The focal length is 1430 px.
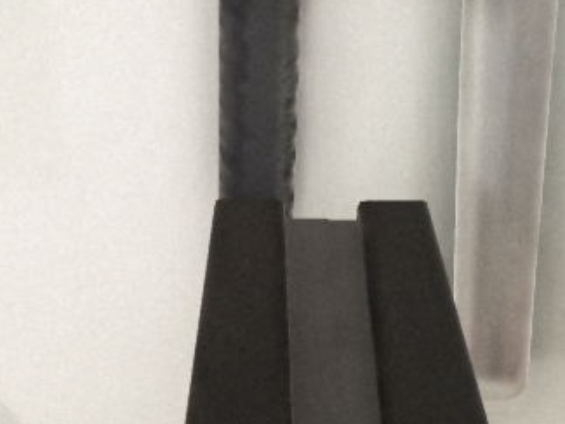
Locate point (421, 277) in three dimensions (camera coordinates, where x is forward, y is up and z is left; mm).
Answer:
(87, -4, -8)

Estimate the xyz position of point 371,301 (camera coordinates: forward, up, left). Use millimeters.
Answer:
(86, -5, -5)

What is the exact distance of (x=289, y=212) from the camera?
14.2cm

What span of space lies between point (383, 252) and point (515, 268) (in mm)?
57

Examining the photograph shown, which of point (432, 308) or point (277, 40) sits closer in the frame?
point (432, 308)

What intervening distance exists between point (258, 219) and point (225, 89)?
44 mm

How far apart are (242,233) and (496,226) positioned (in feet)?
0.18

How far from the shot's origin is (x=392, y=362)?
0.267 ft

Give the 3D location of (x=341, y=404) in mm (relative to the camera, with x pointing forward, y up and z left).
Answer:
(80, -11, -3)

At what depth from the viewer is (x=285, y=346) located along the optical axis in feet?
0.27

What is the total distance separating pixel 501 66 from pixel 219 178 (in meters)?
0.03

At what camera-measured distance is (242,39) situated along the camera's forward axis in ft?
0.42

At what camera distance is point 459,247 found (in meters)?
0.14

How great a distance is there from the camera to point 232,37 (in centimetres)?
12.9

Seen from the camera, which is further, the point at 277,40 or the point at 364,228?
the point at 277,40

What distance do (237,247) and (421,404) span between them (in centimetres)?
1.7

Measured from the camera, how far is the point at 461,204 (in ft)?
0.46

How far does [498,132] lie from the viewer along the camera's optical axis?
0.13m

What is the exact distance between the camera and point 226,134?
137 mm
